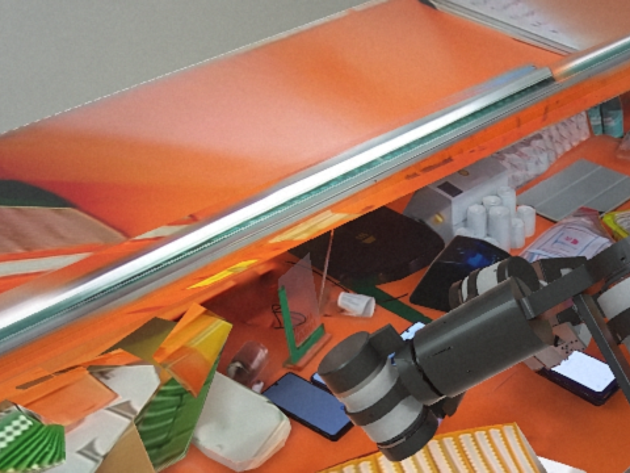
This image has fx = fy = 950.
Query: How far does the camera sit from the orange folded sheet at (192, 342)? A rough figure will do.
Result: 5 feet
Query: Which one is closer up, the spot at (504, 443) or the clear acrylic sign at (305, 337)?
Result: the spot at (504, 443)
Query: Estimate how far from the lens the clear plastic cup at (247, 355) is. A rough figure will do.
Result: 5 feet
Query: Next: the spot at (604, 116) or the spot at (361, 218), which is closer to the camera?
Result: the spot at (361, 218)
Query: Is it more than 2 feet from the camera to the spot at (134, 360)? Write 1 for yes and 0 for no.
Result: 1
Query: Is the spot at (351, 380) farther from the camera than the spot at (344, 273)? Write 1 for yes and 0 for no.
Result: 0
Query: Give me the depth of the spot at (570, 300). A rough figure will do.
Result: 3 feet
